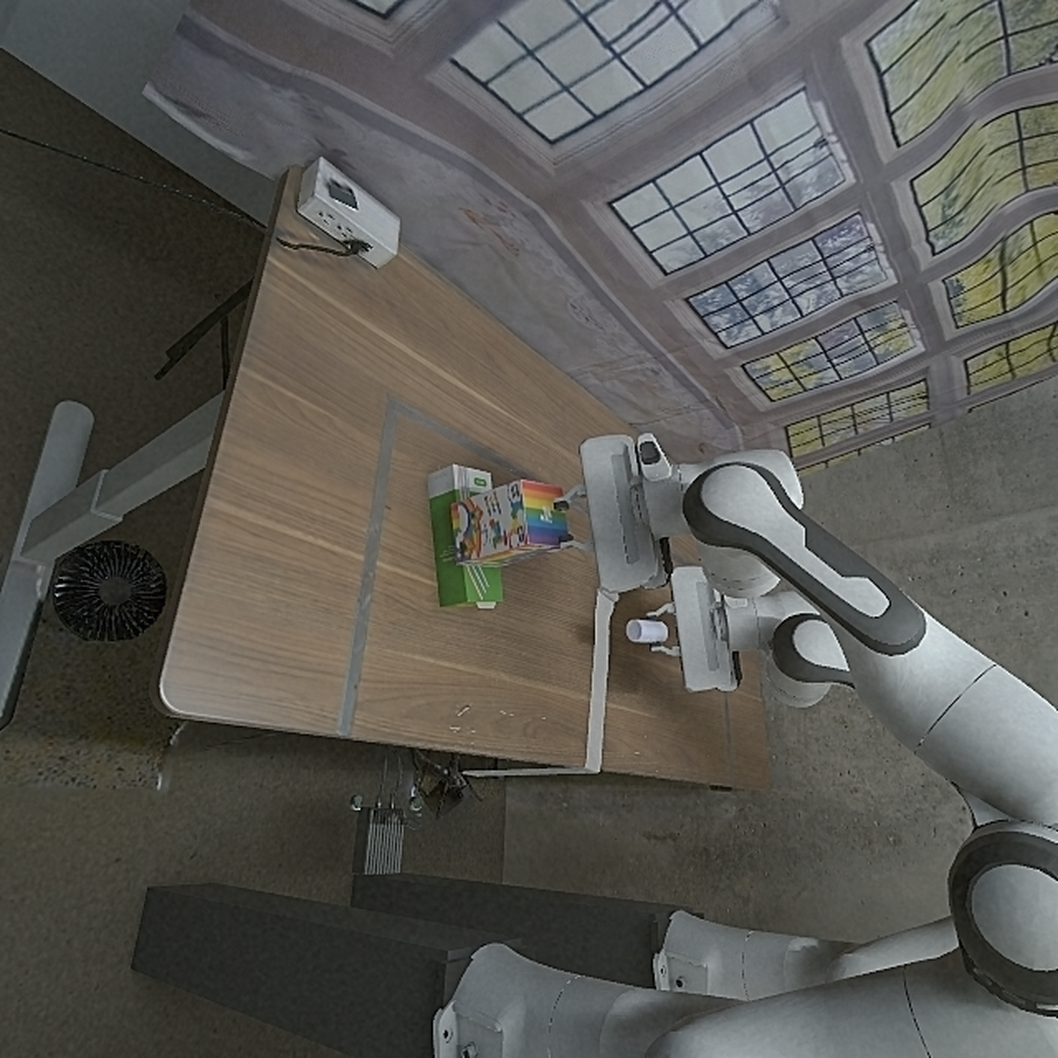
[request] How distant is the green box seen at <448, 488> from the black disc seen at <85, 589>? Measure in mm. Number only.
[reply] 844
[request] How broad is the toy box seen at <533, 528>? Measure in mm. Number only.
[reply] 143
